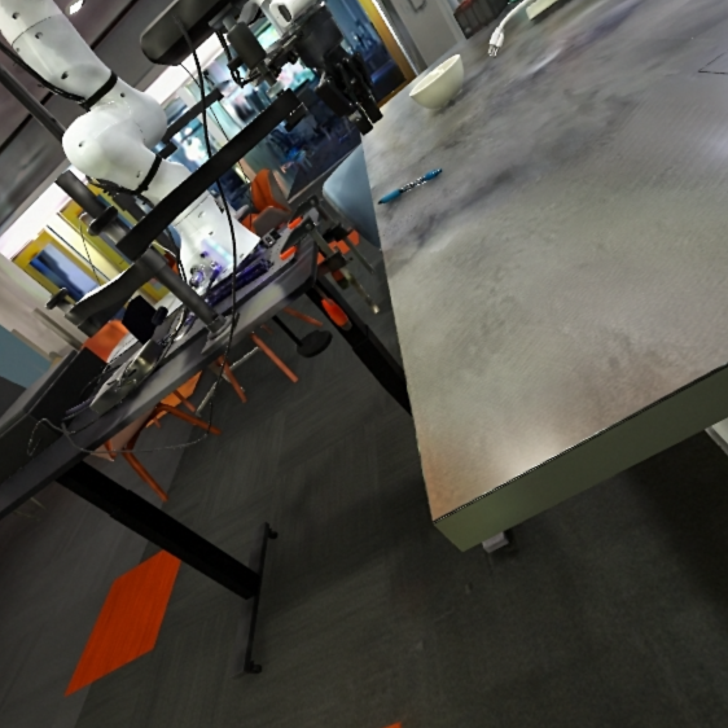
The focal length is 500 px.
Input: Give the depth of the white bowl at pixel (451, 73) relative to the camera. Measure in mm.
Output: 1085
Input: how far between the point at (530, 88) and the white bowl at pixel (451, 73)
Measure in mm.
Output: 326
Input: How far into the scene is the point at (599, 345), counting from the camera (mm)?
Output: 326
